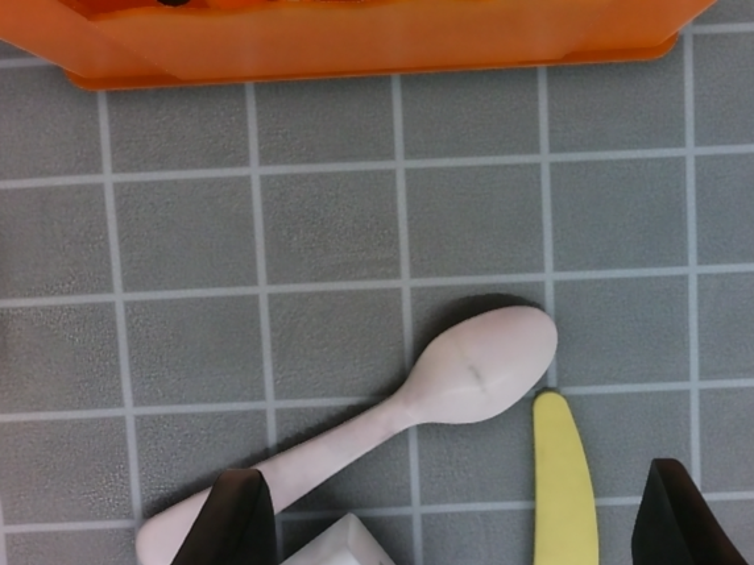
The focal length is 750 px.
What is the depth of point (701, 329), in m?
0.252
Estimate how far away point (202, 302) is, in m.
0.251
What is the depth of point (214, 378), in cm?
25.3
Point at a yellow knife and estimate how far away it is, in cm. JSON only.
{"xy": [571, 503], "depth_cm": 25.2}
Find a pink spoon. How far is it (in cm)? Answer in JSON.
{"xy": [448, 377], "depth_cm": 24.1}
